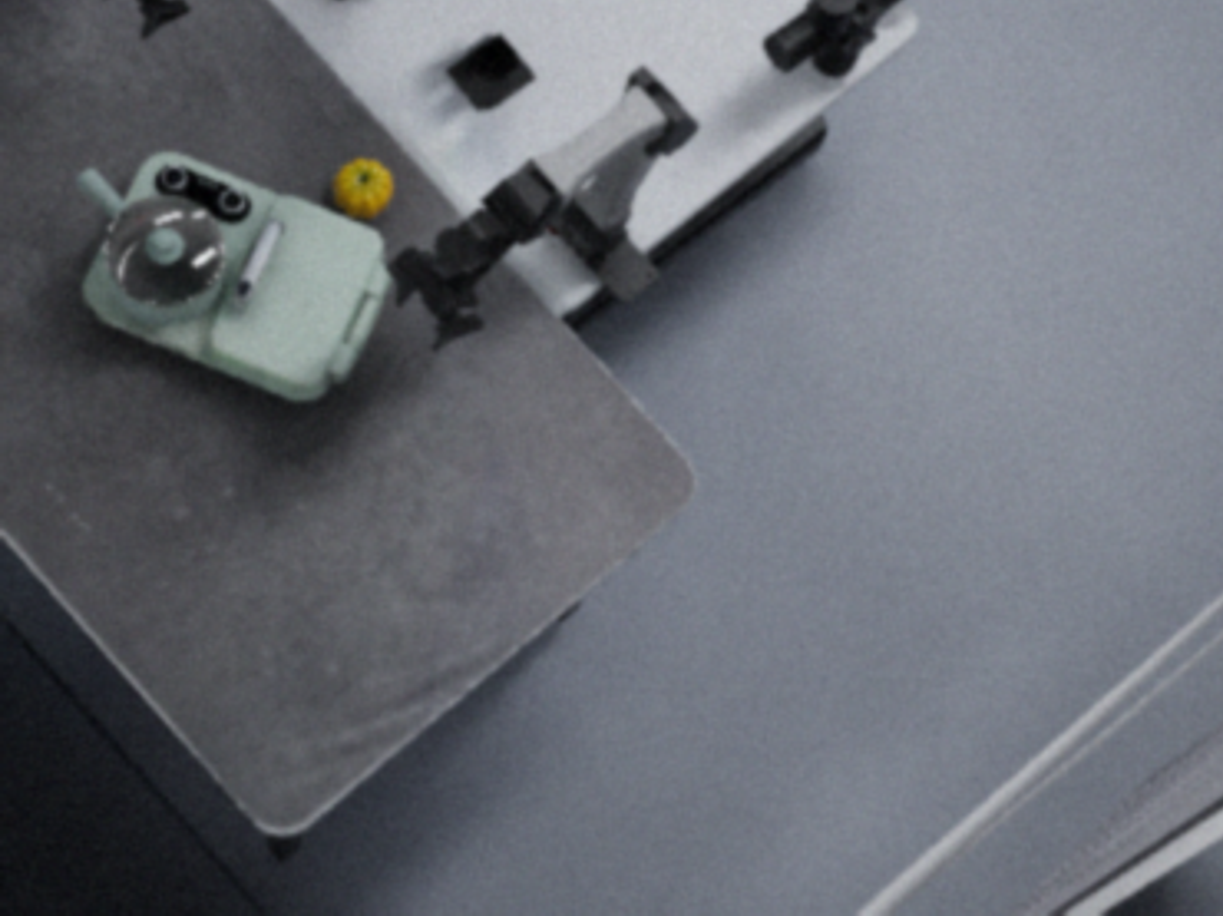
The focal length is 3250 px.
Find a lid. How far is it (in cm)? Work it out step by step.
Position in the image: (153, 233)
Opposite edges: (105, 249), (223, 249)
Size in pixels = 223 - 105 = 118 px
Real size ≈ 15.5 cm
Depth = focal length × real size / size in pixels = 3250 × 15.5 / 118 = 426.9 cm
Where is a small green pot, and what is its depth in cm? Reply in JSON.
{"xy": [206, 299], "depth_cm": 437.6}
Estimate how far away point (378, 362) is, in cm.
450.1
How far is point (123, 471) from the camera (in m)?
4.388
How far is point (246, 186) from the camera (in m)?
4.486
